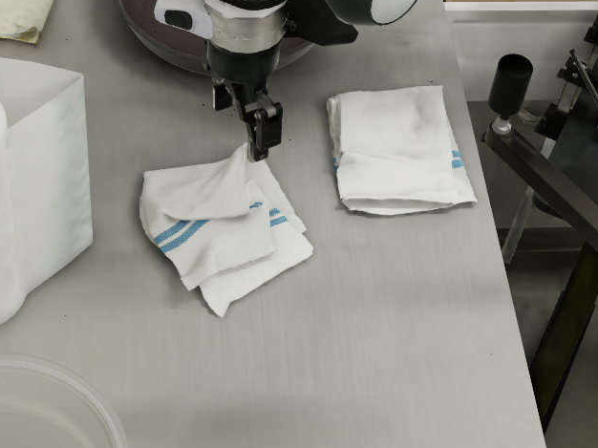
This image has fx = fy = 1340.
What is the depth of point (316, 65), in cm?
177.8
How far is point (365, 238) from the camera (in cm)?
159.5
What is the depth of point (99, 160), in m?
1.647
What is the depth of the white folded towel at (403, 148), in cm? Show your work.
Real span ~ 16.1 cm
Endpoints: (333, 158), (455, 142)
Span in pixels = sqrt((455 - 333)**2 + (158 - 142)**2) = 123 px
Depth = focal length * real span / span in pixels = 1340 * 16.1 / 123 = 175.4 cm
